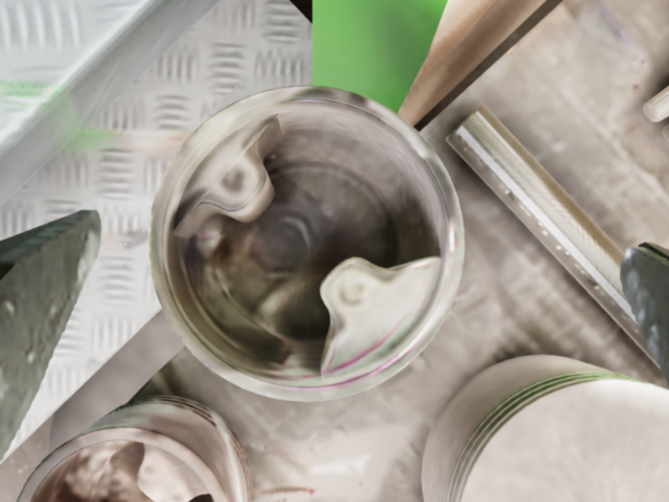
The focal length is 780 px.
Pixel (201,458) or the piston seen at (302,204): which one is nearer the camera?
pixel (201,458)
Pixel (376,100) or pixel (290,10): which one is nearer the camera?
pixel (376,100)
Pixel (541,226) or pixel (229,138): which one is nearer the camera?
pixel (229,138)
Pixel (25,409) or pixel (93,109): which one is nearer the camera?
pixel (25,409)
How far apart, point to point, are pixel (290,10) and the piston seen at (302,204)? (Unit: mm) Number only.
334
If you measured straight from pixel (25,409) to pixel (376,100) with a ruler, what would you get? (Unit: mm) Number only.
307
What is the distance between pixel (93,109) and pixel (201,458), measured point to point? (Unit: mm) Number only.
361
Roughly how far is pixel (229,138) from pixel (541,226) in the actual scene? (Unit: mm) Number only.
98
